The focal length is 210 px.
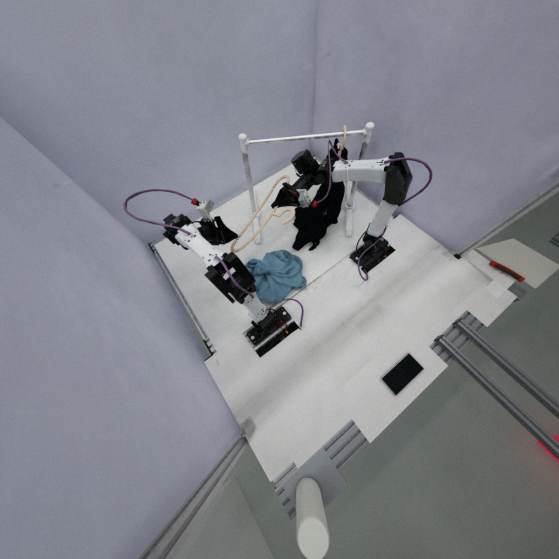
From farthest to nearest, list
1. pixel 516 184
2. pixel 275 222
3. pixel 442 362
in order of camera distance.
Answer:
pixel 275 222
pixel 442 362
pixel 516 184

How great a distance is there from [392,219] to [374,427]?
3.148 ft

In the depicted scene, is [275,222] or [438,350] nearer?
[438,350]

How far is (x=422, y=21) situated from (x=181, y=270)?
1279 mm

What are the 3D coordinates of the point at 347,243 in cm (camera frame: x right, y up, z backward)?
(35.0, 18.2, -106.2)

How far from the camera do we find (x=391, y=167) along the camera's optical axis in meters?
0.617

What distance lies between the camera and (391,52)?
2.449ft

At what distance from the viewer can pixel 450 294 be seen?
36.26 inches

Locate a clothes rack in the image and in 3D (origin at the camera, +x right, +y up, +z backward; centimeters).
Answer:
[241,138], at (-14.2, 52.8, -77.8)

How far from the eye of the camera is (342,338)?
876 millimetres

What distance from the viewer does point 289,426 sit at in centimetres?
76.6

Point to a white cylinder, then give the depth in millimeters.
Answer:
[310,538], 498 millimeters

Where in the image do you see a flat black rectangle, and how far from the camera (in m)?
[397,382], 0.790 m

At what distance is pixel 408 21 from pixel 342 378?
123.7 cm

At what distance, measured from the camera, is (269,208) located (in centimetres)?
119.3

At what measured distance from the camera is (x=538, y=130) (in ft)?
1.909

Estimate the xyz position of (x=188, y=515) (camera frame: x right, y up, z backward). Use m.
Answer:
(-0.157, -0.407, -0.358)

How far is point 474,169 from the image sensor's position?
0.747 m

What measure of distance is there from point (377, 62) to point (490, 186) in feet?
2.065

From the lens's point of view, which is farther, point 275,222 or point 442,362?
point 275,222

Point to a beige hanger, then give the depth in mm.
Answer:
(292, 211), 774 mm
